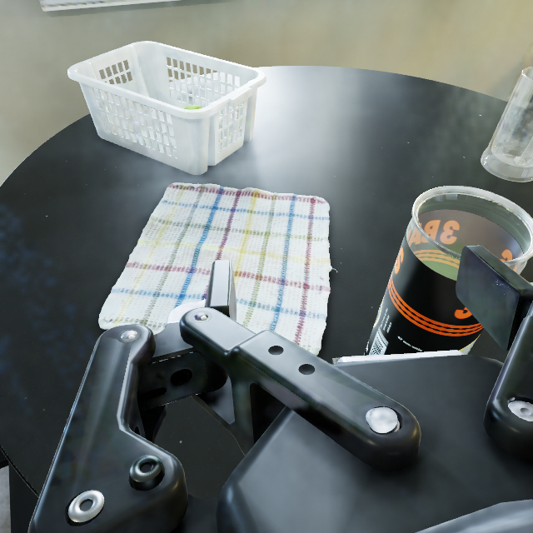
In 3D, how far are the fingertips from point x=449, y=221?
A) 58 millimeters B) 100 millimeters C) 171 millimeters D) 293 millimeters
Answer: C
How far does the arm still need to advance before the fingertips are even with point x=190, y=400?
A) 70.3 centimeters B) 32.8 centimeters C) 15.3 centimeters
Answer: C
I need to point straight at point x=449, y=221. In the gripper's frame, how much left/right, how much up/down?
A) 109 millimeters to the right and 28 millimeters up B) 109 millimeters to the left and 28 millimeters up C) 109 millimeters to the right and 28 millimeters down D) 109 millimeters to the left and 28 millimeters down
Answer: C
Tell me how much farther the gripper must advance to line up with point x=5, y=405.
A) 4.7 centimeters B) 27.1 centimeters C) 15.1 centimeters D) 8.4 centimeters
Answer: C
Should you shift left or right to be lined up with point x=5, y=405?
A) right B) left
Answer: B
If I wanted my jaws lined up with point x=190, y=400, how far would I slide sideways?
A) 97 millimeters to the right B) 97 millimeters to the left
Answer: B
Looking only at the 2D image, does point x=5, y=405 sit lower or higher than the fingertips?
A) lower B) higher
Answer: A
